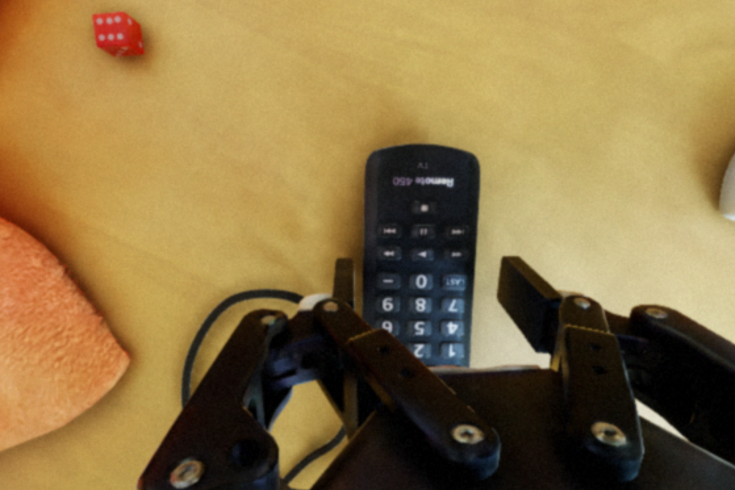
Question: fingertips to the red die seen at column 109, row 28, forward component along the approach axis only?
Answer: 3.4 cm.

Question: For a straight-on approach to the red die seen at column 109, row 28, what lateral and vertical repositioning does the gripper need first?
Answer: 13.9 cm to the left and 10.4 cm up.

